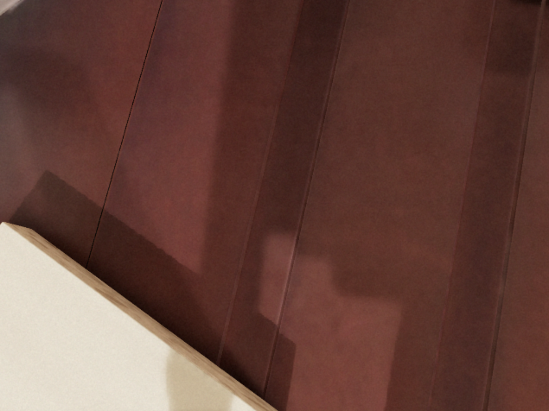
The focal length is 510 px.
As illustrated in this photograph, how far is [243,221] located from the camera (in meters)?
0.174

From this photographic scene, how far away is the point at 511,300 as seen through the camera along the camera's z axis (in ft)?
0.527

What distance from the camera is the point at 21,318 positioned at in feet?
0.516

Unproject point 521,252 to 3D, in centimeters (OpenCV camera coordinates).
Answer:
(7.9, 1.5, 16.3)

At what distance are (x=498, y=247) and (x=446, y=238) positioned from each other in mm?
17

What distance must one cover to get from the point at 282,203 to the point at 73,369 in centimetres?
8.4

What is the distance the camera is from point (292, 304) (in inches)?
6.58

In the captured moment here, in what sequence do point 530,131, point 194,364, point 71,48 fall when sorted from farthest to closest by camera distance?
point 71,48 > point 530,131 > point 194,364

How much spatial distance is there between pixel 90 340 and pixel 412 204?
111 millimetres

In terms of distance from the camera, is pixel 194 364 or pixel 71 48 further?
pixel 71 48

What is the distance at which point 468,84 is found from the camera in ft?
0.576

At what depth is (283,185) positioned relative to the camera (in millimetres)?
176

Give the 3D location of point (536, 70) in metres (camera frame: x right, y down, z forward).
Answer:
(0.090, -0.046, 0.174)

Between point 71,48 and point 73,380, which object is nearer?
point 73,380

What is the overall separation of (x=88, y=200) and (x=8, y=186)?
3.2cm

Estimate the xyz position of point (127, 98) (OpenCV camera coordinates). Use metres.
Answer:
(-0.054, -0.040, 0.187)

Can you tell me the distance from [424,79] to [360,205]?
50 millimetres

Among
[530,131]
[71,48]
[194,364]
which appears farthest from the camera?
[71,48]

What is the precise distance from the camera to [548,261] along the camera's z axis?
16.2cm

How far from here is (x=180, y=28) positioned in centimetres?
19.1

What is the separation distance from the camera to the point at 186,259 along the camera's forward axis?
0.569 feet

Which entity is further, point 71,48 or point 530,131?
point 71,48

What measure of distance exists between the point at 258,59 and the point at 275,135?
30mm
